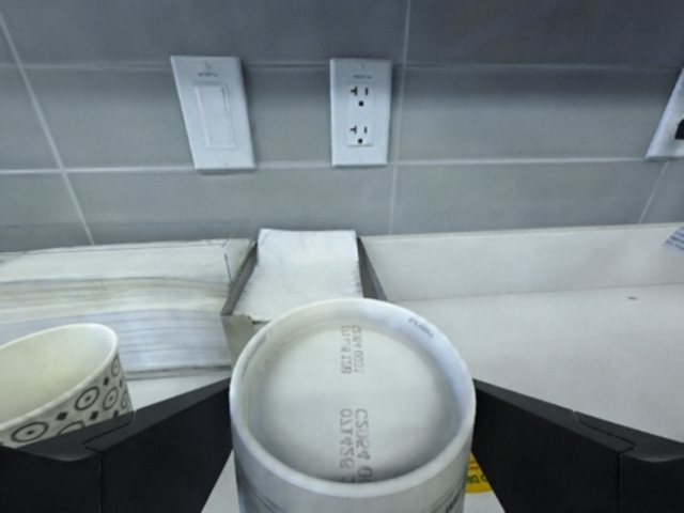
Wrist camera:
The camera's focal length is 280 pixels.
Say whether pixel (135, 151) sits closer to the lens than pixel (248, 306) does.
A: Yes
B: No
Answer: B
Report the depth value at pixel (621, 62).
A: 70.2 centimetres
B: 33.9 centimetres
Answer: B
Can you tell if pixel (231, 357) is closer to the camera than pixel (114, 218)?
A: Yes
B: No
Answer: A
Which of pixel (219, 126) or pixel (521, 286) is the shorter distance from the camera?
A: pixel (219, 126)
B: pixel (521, 286)
Answer: A
